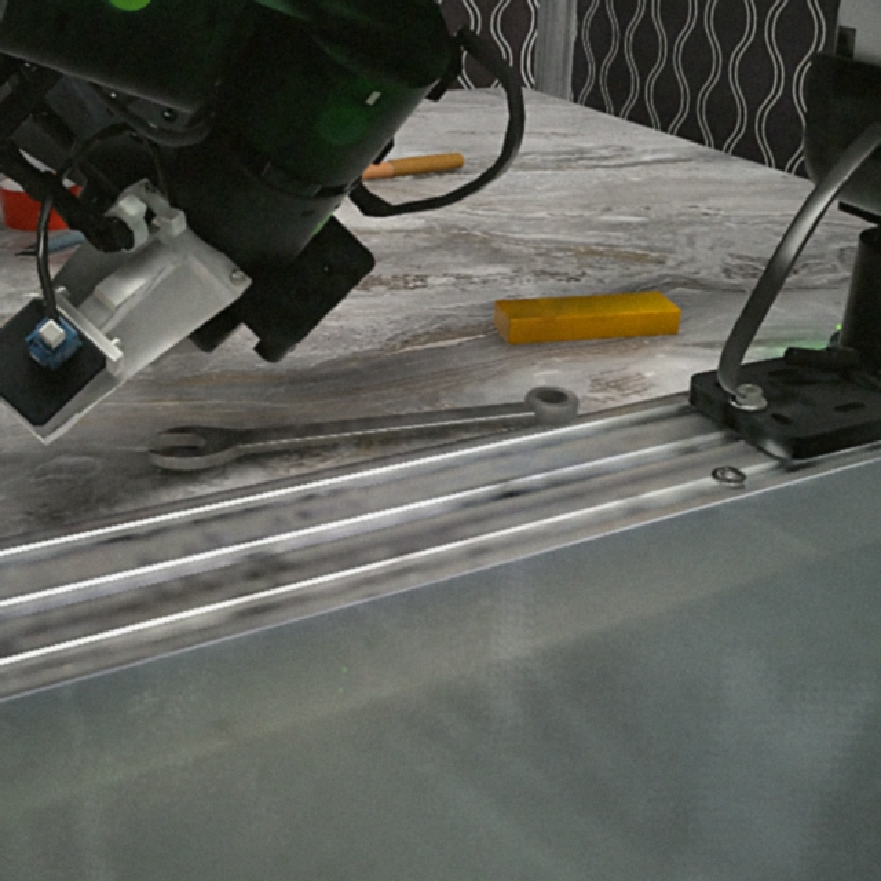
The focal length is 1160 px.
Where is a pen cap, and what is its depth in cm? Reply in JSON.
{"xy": [401, 164], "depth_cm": 84.1}
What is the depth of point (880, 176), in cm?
45.2
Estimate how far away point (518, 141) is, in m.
0.378
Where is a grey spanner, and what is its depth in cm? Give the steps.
Pixel: (287, 437)
Edge pixels: (148, 452), (579, 404)
Span in the image = √((579 - 148)² + (452 - 404)²) = 434 px
Real span ≈ 17.6 cm
Depth = focal length × real span / span in the image = 1160 × 17.6 / 434 = 47.0 cm
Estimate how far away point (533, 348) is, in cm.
56.2
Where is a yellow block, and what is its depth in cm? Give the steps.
Pixel: (604, 317)
Edge pixels: (492, 322), (681, 312)
Span in the image = √((681 - 492)² + (322 - 312)²) = 189 px
Real span ≈ 9.4 cm
Depth = focal length × real span / span in the image = 1160 × 9.4 / 189 = 57.7 cm
